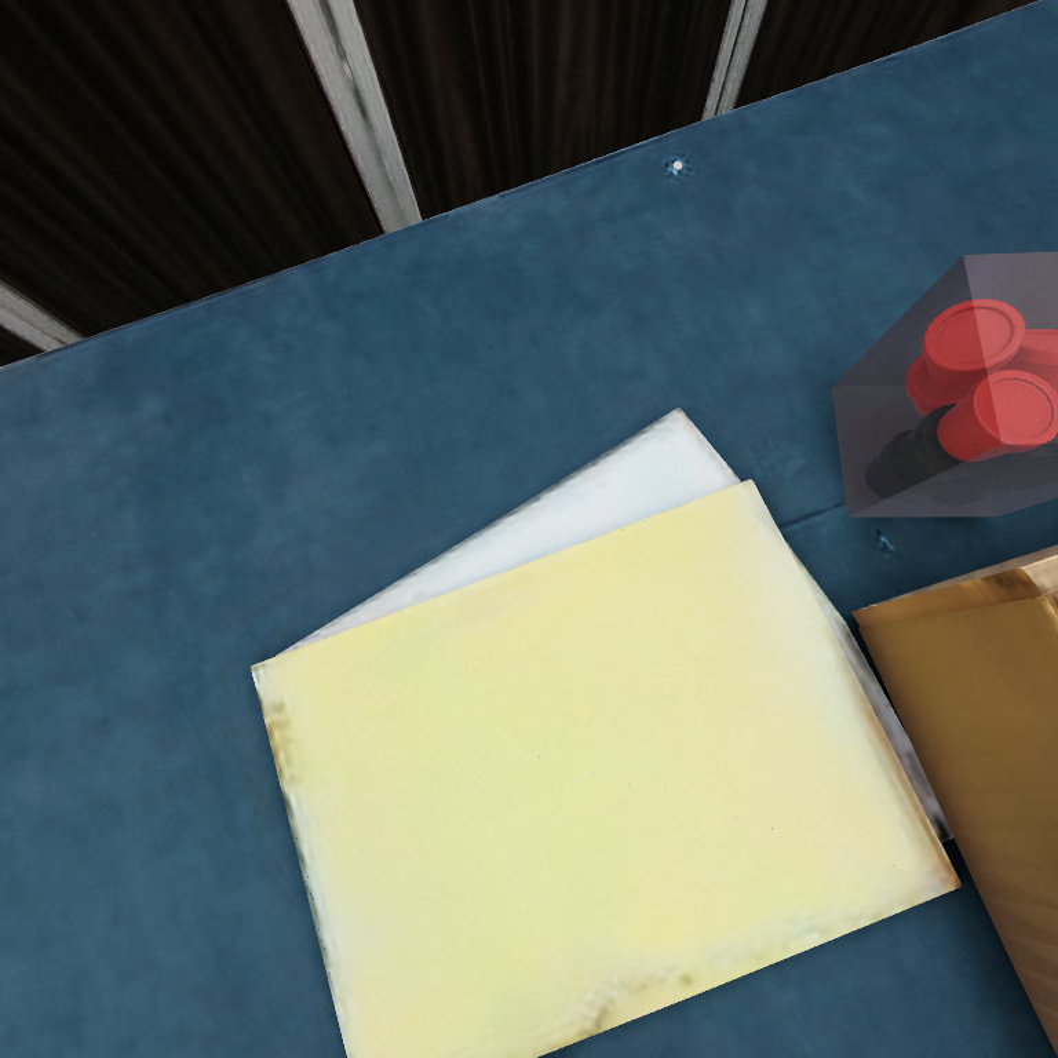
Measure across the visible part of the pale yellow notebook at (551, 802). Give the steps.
Actual span ≈ 29.7 cm
Edges: (307, 894), (862, 686)
Span in the image = sqrt((862 - 307)^2 + (894 - 686)^2) = 593 px
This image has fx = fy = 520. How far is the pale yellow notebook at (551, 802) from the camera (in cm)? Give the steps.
Depth = focal length * actual span / span in the image = 520 * 29.7 / 593 = 26.0 cm
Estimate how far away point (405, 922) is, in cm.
25.3
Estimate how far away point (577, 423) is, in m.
0.315
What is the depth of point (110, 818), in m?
0.281
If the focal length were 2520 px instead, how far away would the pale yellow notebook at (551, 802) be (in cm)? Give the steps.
Depth = focal length * actual span / span in the image = 2520 * 29.7 / 593 = 126.2 cm
